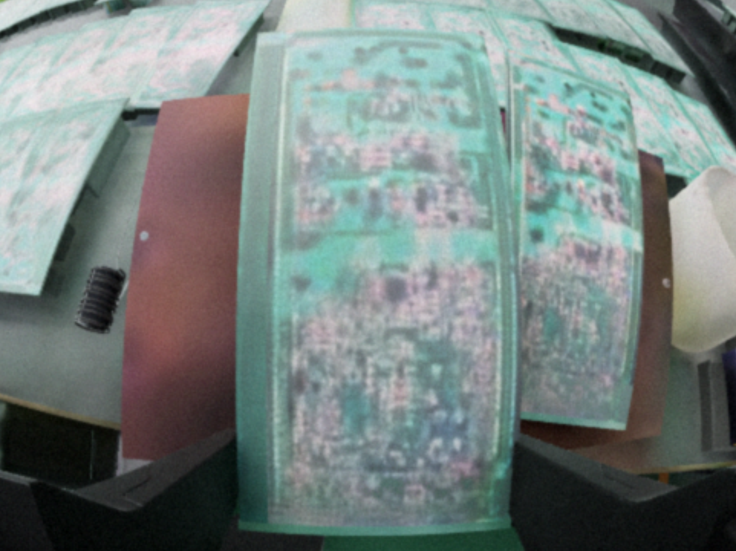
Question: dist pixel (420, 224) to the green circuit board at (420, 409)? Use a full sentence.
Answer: A straight line from pixel (420, 224) to the green circuit board at (420, 409) would be 45 millimeters long.

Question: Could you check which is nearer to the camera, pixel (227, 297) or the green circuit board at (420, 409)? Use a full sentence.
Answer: Of the two, pixel (227, 297) and the green circuit board at (420, 409), the one nearest the camera is the green circuit board at (420, 409).

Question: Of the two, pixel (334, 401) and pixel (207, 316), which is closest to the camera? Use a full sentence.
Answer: The nearer to the camera, of pixel (334, 401) and pixel (207, 316), is pixel (334, 401).

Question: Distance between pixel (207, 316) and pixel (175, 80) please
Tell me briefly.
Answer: The estimated distance from pixel (175, 80) to pixel (207, 316) is 183 millimeters.

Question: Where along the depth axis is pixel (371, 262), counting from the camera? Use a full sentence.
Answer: Relative to the camera, pixel (371, 262) sits at a depth of 97 millimeters.

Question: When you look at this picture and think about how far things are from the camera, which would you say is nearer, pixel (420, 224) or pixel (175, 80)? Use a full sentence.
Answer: Of pixel (175, 80) and pixel (420, 224), the one nearer the lens is pixel (420, 224).

